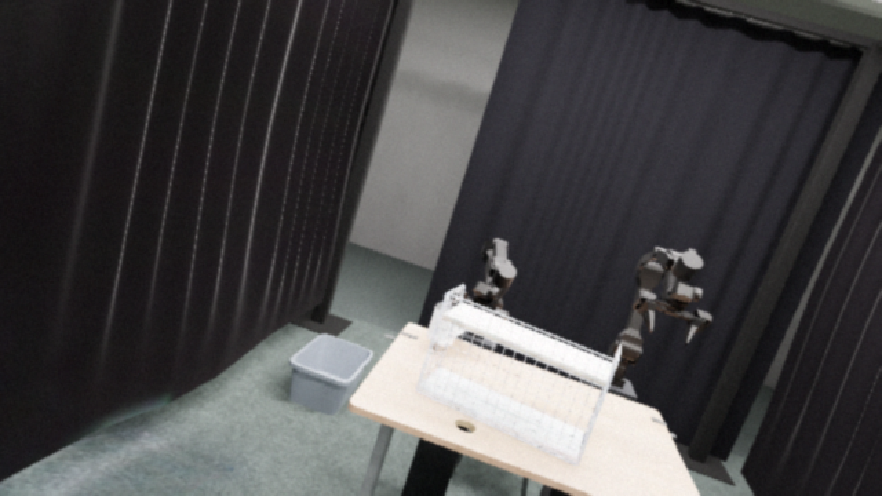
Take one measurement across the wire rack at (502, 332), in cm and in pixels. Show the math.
Actual span ≈ 42.0 cm
Edges: (430, 342), (602, 407)
Span in the image = √((602 − 430)² + (407 − 342)²) = 184 px
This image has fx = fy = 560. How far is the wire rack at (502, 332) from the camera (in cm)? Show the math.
Distance from the camera = focal length × actual span / span in the image = 560 × 42.0 / 184 = 127.8 cm
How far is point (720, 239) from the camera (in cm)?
294.8
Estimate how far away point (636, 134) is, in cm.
293.9
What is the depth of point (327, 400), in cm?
232.8
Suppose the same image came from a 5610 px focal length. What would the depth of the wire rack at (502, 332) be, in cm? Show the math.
Distance from the camera = focal length × actual span / span in the image = 5610 × 42.0 / 184 = 1280.5 cm
